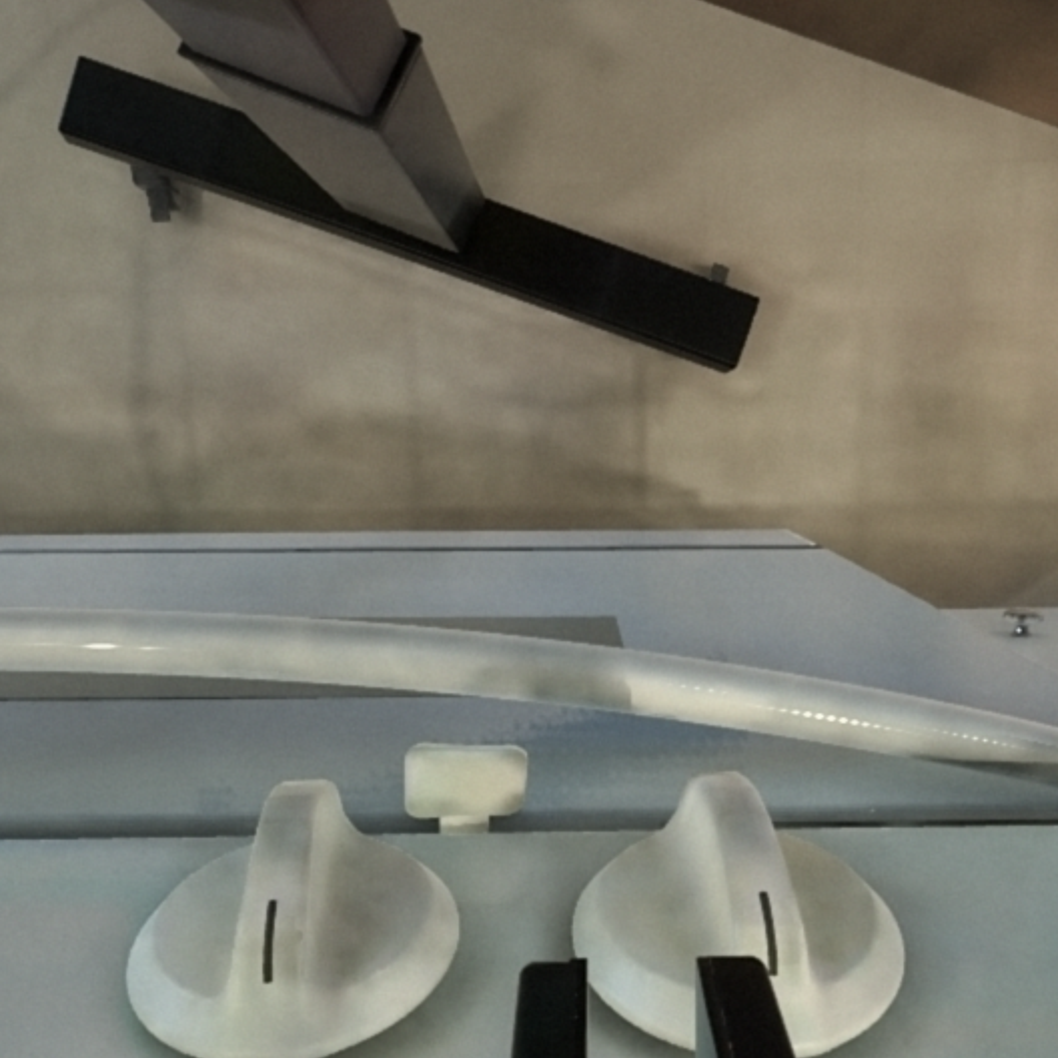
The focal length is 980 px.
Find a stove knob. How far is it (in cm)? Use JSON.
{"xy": [321, 978], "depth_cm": 15.0}
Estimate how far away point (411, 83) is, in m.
0.51
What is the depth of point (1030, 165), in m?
0.94
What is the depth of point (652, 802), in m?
0.26
